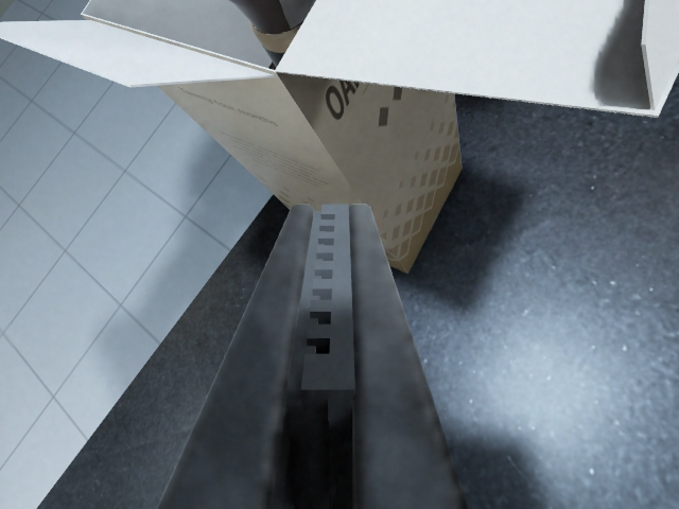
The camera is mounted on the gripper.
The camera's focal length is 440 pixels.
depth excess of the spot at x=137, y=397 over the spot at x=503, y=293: 7.1 cm
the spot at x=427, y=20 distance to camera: 10.9 cm
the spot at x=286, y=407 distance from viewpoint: 3.3 cm
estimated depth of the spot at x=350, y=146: 19.1 cm
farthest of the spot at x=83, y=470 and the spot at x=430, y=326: The spot at x=83, y=470
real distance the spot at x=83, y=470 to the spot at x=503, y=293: 40.0 cm
